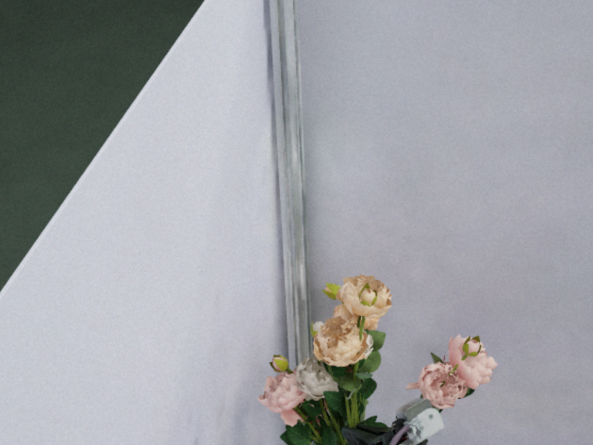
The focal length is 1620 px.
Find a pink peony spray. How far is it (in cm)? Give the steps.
Position in the image: (435, 381)
Edges: (420, 394), (484, 349)
Apparent size = √((484 − 420)² + (394 − 349)²) = 78 px
Real size ≈ 11.1 cm
Depth = focal length × real size ÷ apparent size = 1620 × 11.1 ÷ 78 = 230.5 cm
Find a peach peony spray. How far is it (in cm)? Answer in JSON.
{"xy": [336, 334], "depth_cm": 210.3}
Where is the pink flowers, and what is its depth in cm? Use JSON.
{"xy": [296, 411], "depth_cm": 227.4}
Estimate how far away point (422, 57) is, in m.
2.128
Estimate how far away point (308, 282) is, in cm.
242.3
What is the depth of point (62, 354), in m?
1.658
